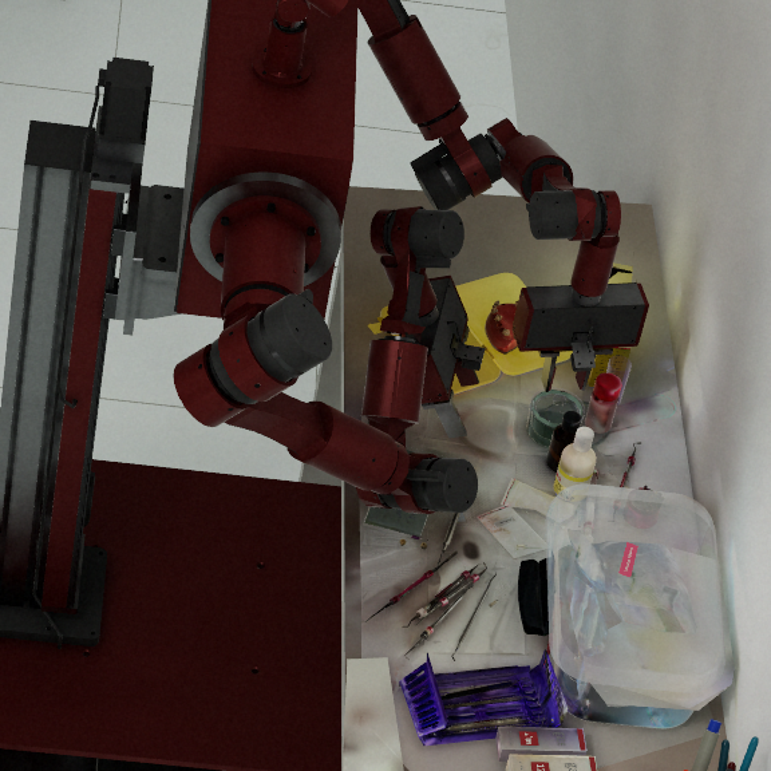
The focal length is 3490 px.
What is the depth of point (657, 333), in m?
4.76
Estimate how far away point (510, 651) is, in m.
4.29
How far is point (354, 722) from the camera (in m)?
4.17
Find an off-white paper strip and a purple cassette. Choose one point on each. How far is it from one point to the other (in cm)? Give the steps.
Off-white paper strip: at (372, 734), depth ≈ 415.7 cm
Purple cassette: at (442, 719), depth ≈ 414.6 cm
Gap in the image plane ≈ 8.5 cm
Depth gap = 415.7 − 414.6 = 1.1 cm
Distance = √(gap in the image plane² + depth gap²) = √(8.5² + 1.1²) = 8.6 cm
